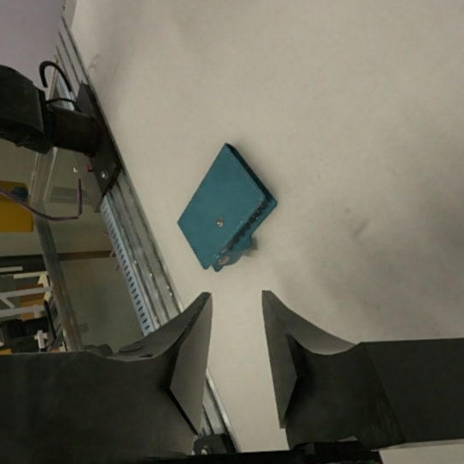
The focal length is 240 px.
lateral delta fingertips to the spot at (x=454, y=51)
(in inches) Round it. Tell me briefly.

Should be 5 in right.

How far must the fingertips go to be at the teal card holder at (x=216, y=219), in inches? Round it. Tell me briefly.

About 5 in from the teal card holder at (x=216, y=219).

Say how far the tool tip is from the spot at (x=271, y=11). (in inches) Round it. Tell me briefly.

About 9 in.

Should the jaws be shifted right to match up with the spot at (x=249, y=109)? Yes or no?

yes

